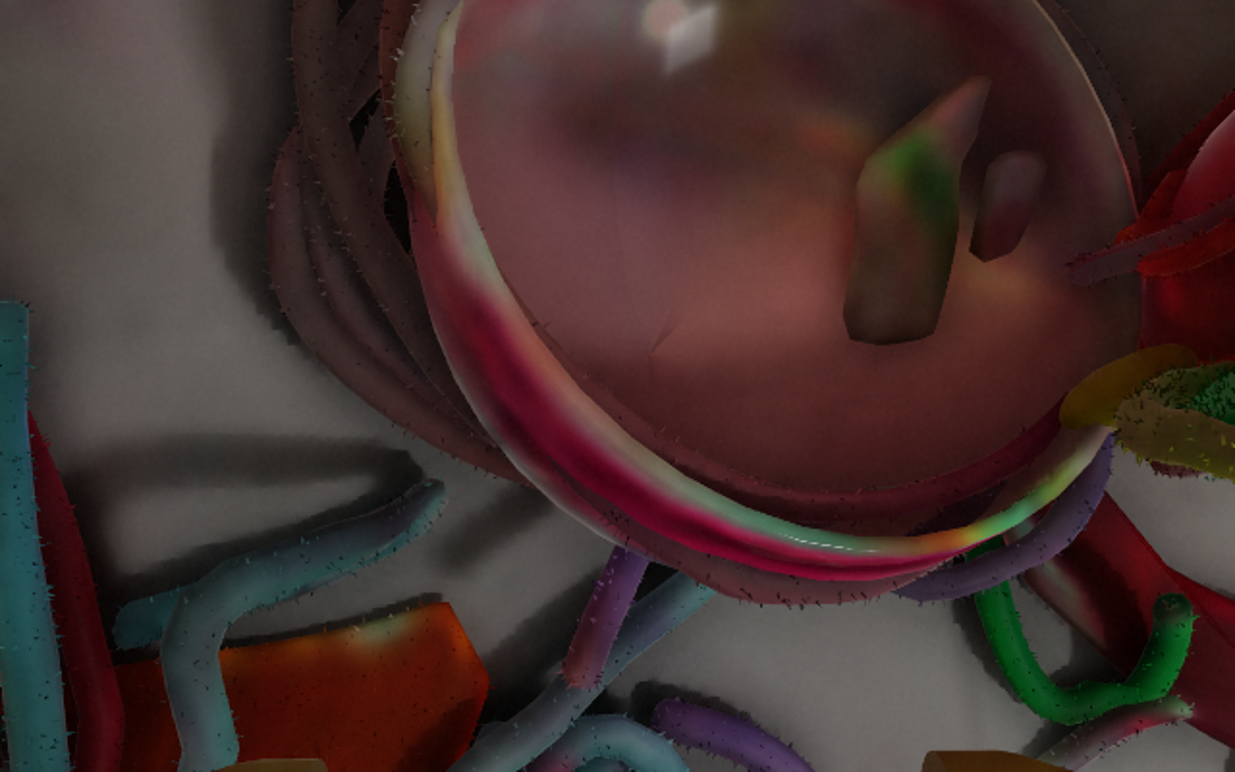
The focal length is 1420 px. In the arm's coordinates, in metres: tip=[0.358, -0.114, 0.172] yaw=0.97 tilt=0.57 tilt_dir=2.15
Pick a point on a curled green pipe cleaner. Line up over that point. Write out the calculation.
Curled green pipe cleaner: at (1162, 647)
Going straight down, the gripper lands at: (427, 586)
Error right in the image ≈ 0.111 m
Error up in the image ≈ -0.013 m
Image right, in the arm's axes = (cos(yaw), sin(yaw)) = (cos(0.97), sin(0.97)) = (0.565, 0.825)
Image up, in the arm's axes = (-sin(yaw), cos(yaw)) = (-0.825, 0.565)
Move = error right × image right + error up × image up = 0.111 × (0.565, 0.825) + (-0.013) × (-0.825, 0.565) = (0.073, 0.084) m
New position = tip + move = (0.358, -0.114) + (0.073, 0.084) = (0.431, -0.030) m
Length of the move = √(0.073² + 0.084²) = 0.111 m
Already lined up (within 0.02 m)? 0.111 ≥ 0.02, so no
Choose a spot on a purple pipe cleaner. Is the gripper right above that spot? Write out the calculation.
Purple pipe cleaner: at (707, 734)
Going straight down, the gripper lands at: (427, 586)
Error right in the image ≈ 0.040 m
Error up in the image ≈ -0.023 m
Image right, in the arm's axes = (cos(yaw), sin(yaw)) = (cos(0.97), sin(0.97)) = (0.565, 0.825)
Image up, in the arm's axes = (-sin(yaw), cos(yaw)) = (-0.825, 0.565)
Move = error right × image right + error up × image up = 0.040 × (0.565, 0.825) + (-0.023) × (-0.825, 0.565) = (0.042, 0.020) m
New position = tip + move = (0.358, -0.114) + (0.042, 0.020) = (0.400, -0.094) m
Length of the move = √(0.042² + 0.020²) = 0.047 m
Lined up (within 0.02 m)? 0.047 ≥ 0.02, so no
